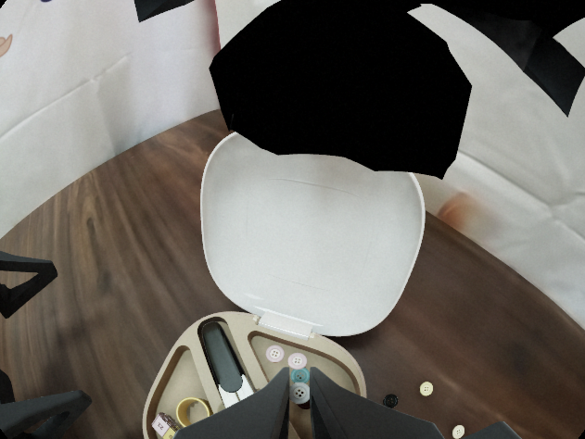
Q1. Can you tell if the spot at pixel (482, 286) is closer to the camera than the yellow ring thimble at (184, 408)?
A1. no

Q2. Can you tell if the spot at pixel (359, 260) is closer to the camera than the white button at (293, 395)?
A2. no

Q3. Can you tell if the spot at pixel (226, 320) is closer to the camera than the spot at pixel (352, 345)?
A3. yes

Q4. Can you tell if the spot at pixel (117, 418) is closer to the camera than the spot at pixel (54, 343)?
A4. yes

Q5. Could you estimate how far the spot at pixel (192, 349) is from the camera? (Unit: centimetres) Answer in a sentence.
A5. The range from the camera to the spot at pixel (192, 349) is 12.4 centimetres.

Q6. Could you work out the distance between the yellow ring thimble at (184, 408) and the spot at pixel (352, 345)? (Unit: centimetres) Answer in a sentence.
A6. As the crow flies, the yellow ring thimble at (184, 408) to the spot at pixel (352, 345) is 12.4 centimetres.

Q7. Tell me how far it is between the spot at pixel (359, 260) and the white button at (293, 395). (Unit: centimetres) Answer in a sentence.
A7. Measured in 3D, the distance from the spot at pixel (359, 260) to the white button at (293, 395) is 7.9 centimetres.

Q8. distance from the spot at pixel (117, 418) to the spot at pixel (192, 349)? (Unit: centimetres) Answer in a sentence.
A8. Measured in 3D, the distance from the spot at pixel (117, 418) to the spot at pixel (192, 349) is 10.9 centimetres.

